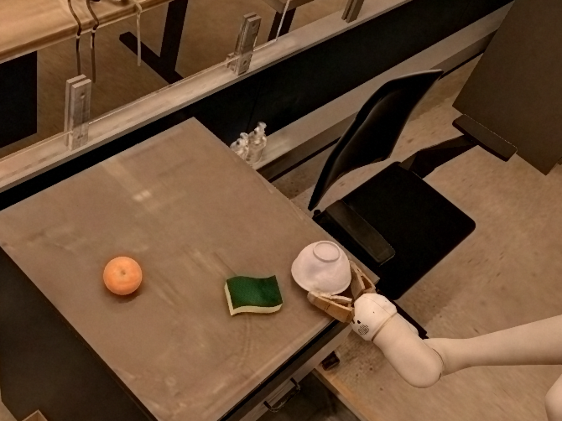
Operator: I'm wondering whether the orange fruit is less wide than 0.1 feet. Answer yes or no.
Robot: No.
Operator: Quick check: the white bowl wider than 0.2 feet? Answer yes or no.
Robot: Yes.
